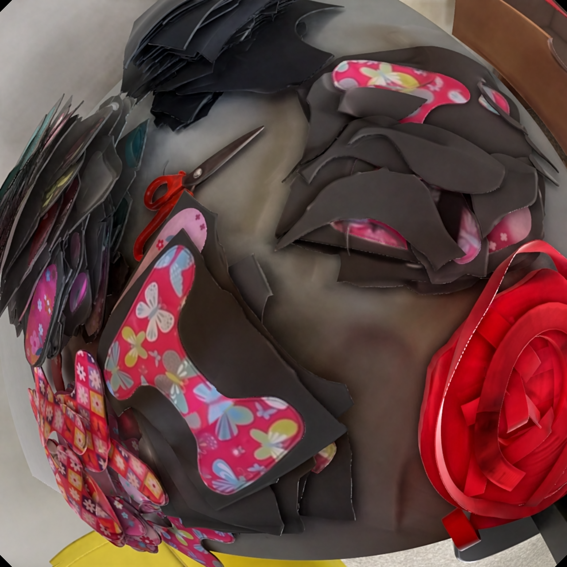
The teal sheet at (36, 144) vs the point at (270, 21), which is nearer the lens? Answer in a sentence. When the teal sheet at (36, 144) and the point at (270, 21) are compared by distance to the camera, the closer is the teal sheet at (36, 144).
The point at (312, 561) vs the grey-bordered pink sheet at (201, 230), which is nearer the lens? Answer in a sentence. When the point at (312, 561) and the grey-bordered pink sheet at (201, 230) are compared by distance to the camera, the closer is the grey-bordered pink sheet at (201, 230).
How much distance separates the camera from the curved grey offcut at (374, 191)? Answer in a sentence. The range from the camera to the curved grey offcut at (374, 191) is 18.7 cm.
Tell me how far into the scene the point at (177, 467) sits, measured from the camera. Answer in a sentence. The point at (177, 467) sits 20.6 cm from the camera.
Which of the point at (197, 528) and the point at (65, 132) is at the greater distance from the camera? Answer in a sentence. Between the point at (197, 528) and the point at (65, 132), the greater distance from the camera belongs to the point at (197, 528).
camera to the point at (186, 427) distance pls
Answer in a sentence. Seen from the camera, the point at (186, 427) lies at a depth of 20.0 cm.
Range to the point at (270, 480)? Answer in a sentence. The point at (270, 480) is at a depth of 16.9 cm.
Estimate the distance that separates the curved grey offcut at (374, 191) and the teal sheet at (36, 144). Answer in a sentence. The curved grey offcut at (374, 191) and the teal sheet at (36, 144) sit about 36.8 cm from each other.
